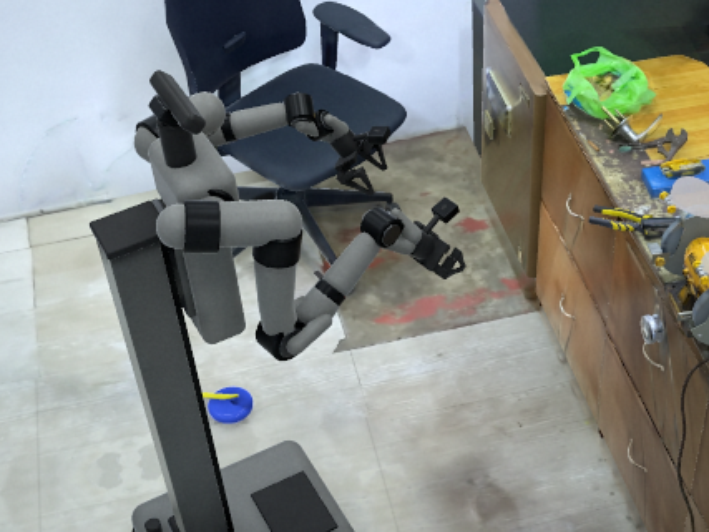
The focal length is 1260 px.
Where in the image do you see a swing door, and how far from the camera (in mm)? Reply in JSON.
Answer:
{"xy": [515, 65], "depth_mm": 3492}

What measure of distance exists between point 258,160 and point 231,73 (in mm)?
367

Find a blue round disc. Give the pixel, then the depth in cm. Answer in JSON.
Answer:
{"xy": [229, 408], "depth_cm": 359.1}

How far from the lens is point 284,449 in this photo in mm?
3272

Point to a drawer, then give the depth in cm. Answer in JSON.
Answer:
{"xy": [625, 436], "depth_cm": 318.4}

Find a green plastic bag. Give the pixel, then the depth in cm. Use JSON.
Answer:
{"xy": [625, 92], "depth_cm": 314.5}

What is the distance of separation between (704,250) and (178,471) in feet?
3.98

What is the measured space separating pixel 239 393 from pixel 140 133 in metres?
1.34

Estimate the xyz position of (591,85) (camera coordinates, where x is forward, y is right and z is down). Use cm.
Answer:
(312.2, 58.7, -44.5)

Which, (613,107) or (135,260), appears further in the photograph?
(613,107)

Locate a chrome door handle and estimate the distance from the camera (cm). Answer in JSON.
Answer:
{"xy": [630, 137], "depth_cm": 305.7}

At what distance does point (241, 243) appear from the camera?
2.25m

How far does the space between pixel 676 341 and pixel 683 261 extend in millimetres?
174

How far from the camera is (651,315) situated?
2.82 m

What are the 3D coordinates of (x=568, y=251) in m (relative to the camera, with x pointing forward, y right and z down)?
(3.404, 0.577, -0.038)

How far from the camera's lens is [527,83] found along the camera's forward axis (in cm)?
340.9

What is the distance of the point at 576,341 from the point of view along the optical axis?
3.47 m

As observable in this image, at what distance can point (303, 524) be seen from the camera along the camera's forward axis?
308.4 cm

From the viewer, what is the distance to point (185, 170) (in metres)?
2.30

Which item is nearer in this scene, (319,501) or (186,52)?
(319,501)

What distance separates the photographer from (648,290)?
2.81m

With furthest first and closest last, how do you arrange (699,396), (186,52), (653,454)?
1. (186,52)
2. (653,454)
3. (699,396)
